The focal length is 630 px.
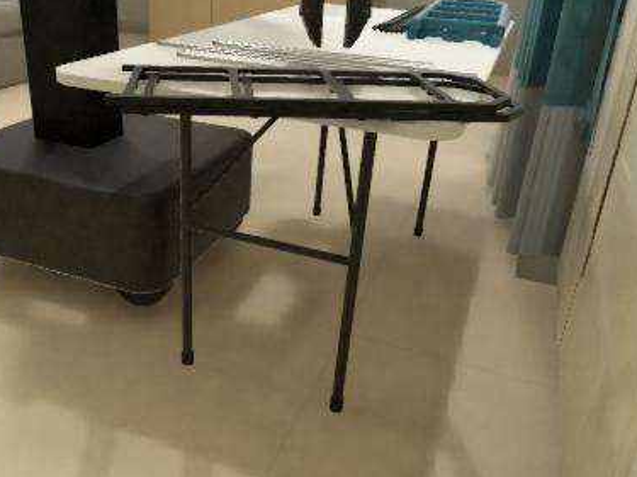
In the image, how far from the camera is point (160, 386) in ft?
4.016

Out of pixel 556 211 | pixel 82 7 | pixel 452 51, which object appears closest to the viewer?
pixel 452 51

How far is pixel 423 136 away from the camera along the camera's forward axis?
776 mm

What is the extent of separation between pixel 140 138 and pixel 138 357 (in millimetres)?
595

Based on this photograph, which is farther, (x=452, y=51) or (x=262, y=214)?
(x=262, y=214)

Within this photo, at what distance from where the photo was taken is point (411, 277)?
1.722 meters

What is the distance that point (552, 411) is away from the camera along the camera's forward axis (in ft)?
4.216

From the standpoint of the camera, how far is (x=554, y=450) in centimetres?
118.8

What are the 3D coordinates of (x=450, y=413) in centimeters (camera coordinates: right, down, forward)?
(25.0, 33.6, 124.7)

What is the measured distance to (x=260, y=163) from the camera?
2437 mm

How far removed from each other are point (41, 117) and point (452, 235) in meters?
1.230

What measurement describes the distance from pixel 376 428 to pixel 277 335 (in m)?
0.335

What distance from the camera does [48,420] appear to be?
110.7 cm

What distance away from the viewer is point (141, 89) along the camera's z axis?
0.867 metres

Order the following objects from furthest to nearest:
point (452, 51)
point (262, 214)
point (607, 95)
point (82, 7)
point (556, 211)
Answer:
point (262, 214), point (556, 211), point (607, 95), point (82, 7), point (452, 51)

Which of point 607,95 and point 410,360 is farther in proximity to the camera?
point 607,95

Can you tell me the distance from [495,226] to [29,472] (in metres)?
1.549

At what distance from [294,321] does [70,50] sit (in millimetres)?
814

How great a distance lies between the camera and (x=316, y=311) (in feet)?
5.006

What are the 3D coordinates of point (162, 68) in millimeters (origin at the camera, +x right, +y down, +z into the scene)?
(-219, -237, 862)

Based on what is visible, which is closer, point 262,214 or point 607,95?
point 607,95

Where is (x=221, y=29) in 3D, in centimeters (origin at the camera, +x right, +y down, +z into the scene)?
(-21.4, -45.8, 136.6)

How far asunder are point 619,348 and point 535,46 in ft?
3.824
